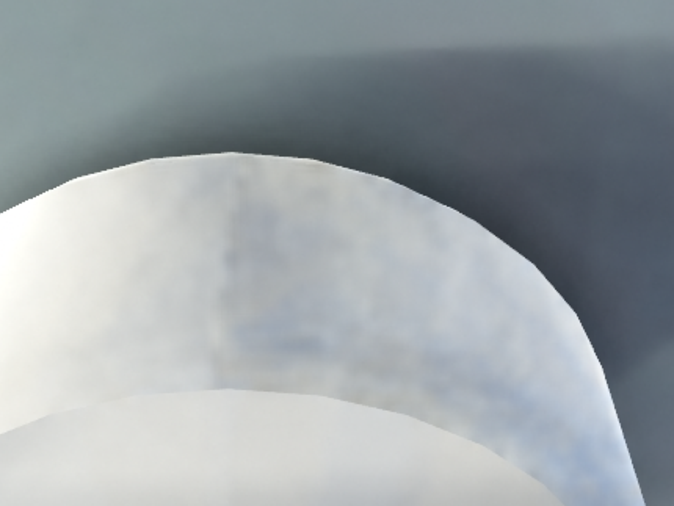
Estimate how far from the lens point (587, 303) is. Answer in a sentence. I'd estimate 14.0 cm.
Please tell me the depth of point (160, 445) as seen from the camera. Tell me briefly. Roughly 9.1 cm from the viewpoint.
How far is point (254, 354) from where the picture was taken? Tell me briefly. Roughly 8.9 cm from the viewpoint.
